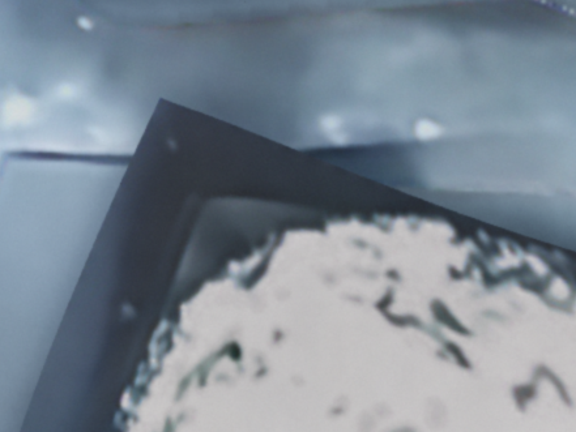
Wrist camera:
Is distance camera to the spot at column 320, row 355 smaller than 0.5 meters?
yes
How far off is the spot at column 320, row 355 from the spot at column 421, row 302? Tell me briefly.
0.036 meters
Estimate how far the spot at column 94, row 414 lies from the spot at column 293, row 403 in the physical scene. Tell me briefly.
Best guess: 0.066 meters.
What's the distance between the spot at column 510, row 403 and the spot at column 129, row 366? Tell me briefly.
About 0.119 meters.
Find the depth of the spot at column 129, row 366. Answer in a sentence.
The depth is 0.297 meters.
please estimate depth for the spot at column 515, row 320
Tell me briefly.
Somewhere near 0.294 meters.
